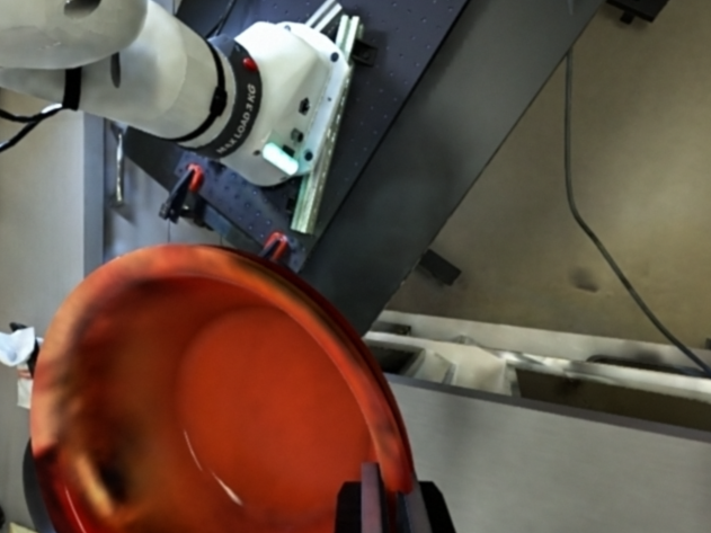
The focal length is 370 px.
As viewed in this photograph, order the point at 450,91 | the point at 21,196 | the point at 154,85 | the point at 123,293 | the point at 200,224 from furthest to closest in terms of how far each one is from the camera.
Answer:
the point at 21,196 → the point at 200,224 → the point at 450,91 → the point at 154,85 → the point at 123,293

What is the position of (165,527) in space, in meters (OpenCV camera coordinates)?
(-0.086, 0.120, 0.160)

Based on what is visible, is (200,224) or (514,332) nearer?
(200,224)

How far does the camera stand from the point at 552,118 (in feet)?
4.17

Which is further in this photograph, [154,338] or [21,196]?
[21,196]

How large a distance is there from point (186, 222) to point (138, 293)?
0.97m

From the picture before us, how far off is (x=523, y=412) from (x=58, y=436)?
47.3cm

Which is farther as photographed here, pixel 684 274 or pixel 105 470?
pixel 684 274

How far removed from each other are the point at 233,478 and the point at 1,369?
1018mm

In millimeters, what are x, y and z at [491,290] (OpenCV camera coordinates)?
(504, 96, 1336)

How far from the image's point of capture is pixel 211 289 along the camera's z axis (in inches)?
5.80

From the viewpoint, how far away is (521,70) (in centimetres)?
48.0

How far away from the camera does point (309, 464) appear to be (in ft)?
0.54

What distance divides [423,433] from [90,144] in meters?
0.82

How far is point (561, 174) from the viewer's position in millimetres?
1260

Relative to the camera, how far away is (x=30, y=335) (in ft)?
2.19

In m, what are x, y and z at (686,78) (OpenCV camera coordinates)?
(1.013, -0.565, 1.144)

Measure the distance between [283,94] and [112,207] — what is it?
0.59m

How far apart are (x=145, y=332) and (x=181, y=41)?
298 millimetres

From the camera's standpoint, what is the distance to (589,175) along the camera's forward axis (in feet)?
4.04

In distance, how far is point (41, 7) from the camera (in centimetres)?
19.4

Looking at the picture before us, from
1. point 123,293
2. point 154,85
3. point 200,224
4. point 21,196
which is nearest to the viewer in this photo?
point 123,293

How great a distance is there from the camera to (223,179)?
63.2 cm
